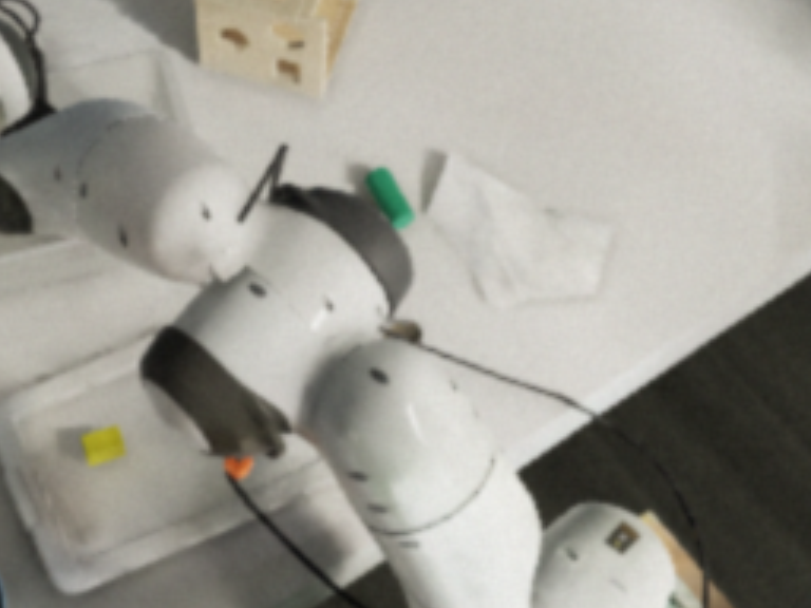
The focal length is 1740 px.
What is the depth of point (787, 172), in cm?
181.0
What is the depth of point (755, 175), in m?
1.810
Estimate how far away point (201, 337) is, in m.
1.195
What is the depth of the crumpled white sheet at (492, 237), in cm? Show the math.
Real size: about 18.6 cm
Opposite edges: (427, 207), (595, 286)
Apparent size = sqrt((595 - 427)^2 + (286 - 207)^2) = 186 px
Depth = focal length * real size / apparent size = 1740 * 18.6 / 186 = 174.0 cm
